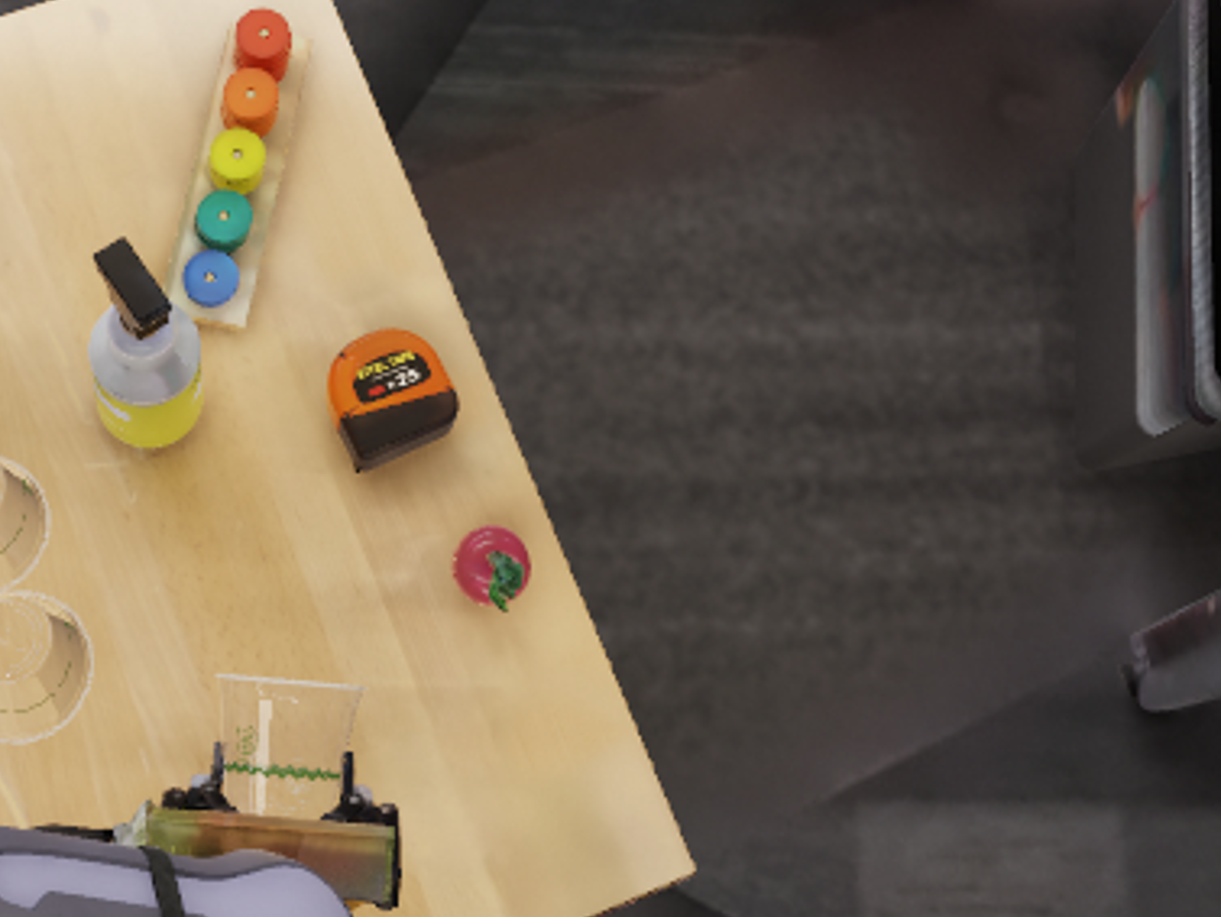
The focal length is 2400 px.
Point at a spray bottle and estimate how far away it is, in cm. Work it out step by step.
Pixel: (160, 406)
Endpoints: (94, 378), (200, 372)
Span in the image = √((200 − 94)² + (378 − 372)²) = 106 px
Actual span ≈ 6.4 cm
Distance = focal length × actual span ÷ span in the image = 2400 × 6.4 ÷ 106 = 144.9 cm
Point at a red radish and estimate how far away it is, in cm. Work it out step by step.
Pixel: (497, 565)
Endpoints: (455, 547), (527, 583)
Span in the image = √((527 − 455)² + (583 − 547)²) = 80 px
Actual span ≈ 5.1 cm
Distance = focal length × actual span ÷ span in the image = 2400 × 5.1 ÷ 80 = 153.0 cm
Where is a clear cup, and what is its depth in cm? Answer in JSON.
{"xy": [43, 678], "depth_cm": 143.0}
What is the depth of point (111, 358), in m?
1.448
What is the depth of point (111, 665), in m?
1.523
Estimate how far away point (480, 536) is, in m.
1.525
